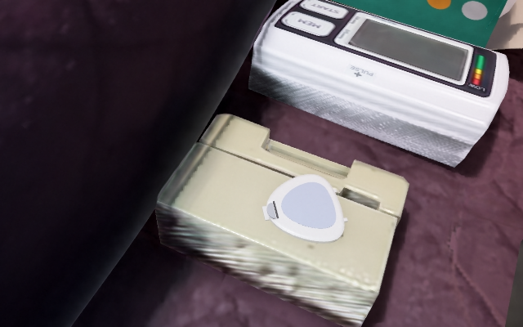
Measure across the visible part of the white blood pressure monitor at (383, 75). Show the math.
Real size ≈ 12.9 cm
Edges: (260, 30), (494, 116)
Apparent size = √((494 − 260)² + (116 − 30)²) = 249 px
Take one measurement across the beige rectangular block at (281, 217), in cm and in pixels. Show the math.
Real size ≈ 9.8 cm
Edges: (172, 177), (388, 257)
Apparent size = √((388 − 172)² + (257 − 177)²) = 230 px
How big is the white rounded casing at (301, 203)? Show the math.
Real size ≈ 3.4 cm
Edges: (277, 188), (343, 230)
Apparent size = √((343 − 277)² + (230 − 188)²) = 78 px
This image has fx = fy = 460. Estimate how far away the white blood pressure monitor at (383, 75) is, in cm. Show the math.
Depth = focal length × real size / apparent size = 460 × 12.9 / 249 = 23.8 cm
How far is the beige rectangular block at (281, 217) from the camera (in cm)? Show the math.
Depth = focal length × real size / apparent size = 460 × 9.8 / 230 = 19.6 cm
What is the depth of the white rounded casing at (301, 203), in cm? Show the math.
Depth = focal length × real size / apparent size = 460 × 3.4 / 78 = 20.1 cm
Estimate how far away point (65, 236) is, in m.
0.145
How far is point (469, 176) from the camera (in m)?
0.257
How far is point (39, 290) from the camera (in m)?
0.139
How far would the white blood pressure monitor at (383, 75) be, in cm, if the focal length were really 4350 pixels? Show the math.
Depth = focal length × real size / apparent size = 4350 × 12.9 / 249 = 225.4 cm
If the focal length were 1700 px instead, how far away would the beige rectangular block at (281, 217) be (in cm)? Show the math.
Depth = focal length × real size / apparent size = 1700 × 9.8 / 230 = 72.4 cm
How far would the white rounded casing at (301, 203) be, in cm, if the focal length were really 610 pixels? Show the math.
Depth = focal length × real size / apparent size = 610 × 3.4 / 78 = 26.6 cm
